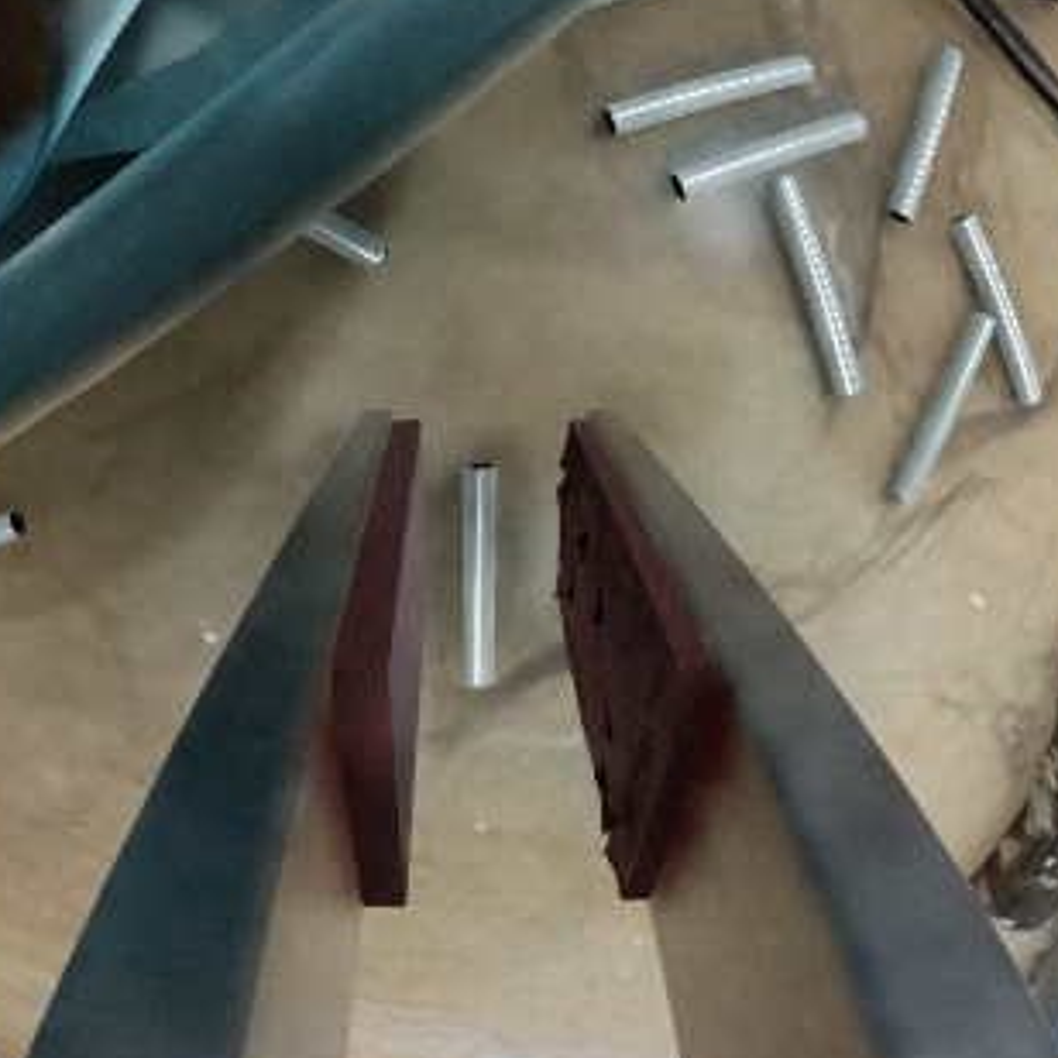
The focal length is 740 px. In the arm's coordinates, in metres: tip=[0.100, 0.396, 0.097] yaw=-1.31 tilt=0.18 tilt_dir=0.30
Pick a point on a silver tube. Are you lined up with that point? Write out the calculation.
Silver tube: at (475, 558)
Going straight down, the gripper lands at: (485, 483)
Gap right in the image ≈ -0.001 m
Gap up in the image ≈ -0.010 m
Image right, in the arm's axes = (cos(yaw), sin(yaw)) = (cos(-1.31), sin(-1.31)) = (0.258, -0.966)
Image up, in the arm's axes = (-sin(yaw), cos(yaw)) = (0.966, 0.258)
Move = gap right * image right + gap up * image up = -0.001 * (0.258, -0.966) + (-0.010) * (0.966, 0.258) = (-0.010, -0.002) m
Target = tip + move = (0.100, 0.396) + (-0.010, -0.002) = (0.090, 0.394) m
Length of the move = sqrt((-0.010)^2 + (-0.002)^2) = 0.010 m
Lined up (within 0.02 m)? 0.010 < 0.02, so yes
